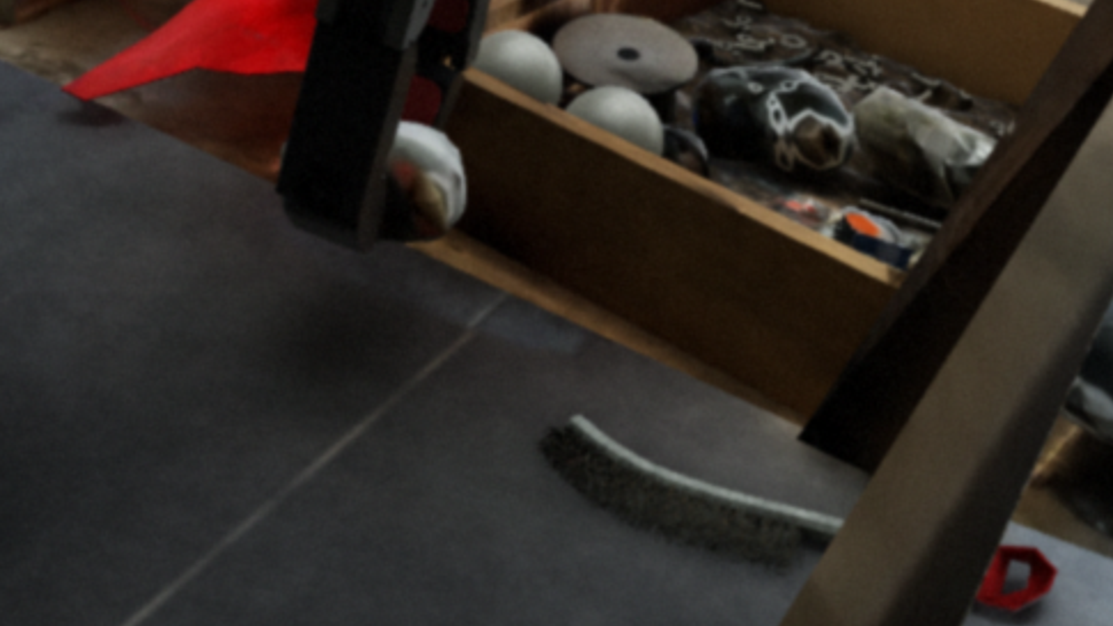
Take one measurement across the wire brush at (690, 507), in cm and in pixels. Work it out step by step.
True size ≈ 13.2 cm
Edges: (539, 447), (797, 550)
Apparent size = √((797 - 539)² + (550 - 447)²) = 278 px
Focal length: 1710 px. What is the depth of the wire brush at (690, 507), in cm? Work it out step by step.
Depth = focal length × true size / apparent size = 1710 × 13.2 / 278 = 81.2 cm
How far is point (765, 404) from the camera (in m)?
0.920
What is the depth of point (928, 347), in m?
0.796
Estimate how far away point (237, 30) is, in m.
1.066
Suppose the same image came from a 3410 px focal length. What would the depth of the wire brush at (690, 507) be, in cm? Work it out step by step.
Depth = focal length × true size / apparent size = 3410 × 13.2 / 278 = 161.9 cm
